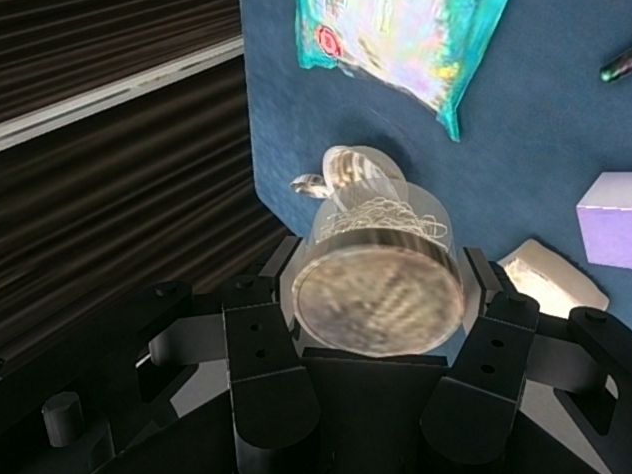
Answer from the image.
Estimate depth: the small round clear container near [372, 204]. No need to be exact. Maybe 14 cm.
I'm trying to figure out how much farther back the spot at pixel [358, 31] is than the spot at pixel [163, 392]. Any idea? No need to be exact. Around 24 cm deeper.
Depth estimate for the spot at pixel [129, 426], please. No need to be exact. Estimated at 10 cm.
At what distance from the camera does the spot at pixel [587, 269] appear? No need to be exact. Roughly 35 cm from the viewpoint.
Give me the depth of the spot at pixel [463, 133]. No need to be exact. It's 37 cm away.
In three-dimensional space, how far apart are the spot at pixel [129, 426] and the small round clear container near [372, 204]? No need to be exact. 9 cm
What's the camera depth reading for the spot at pixel [535, 137]? No need to be exact. 31 cm, roughly.
how far away is the spot at pixel [358, 31] from the spot at pixel [463, 133]
No need to be exact. Roughly 13 cm.
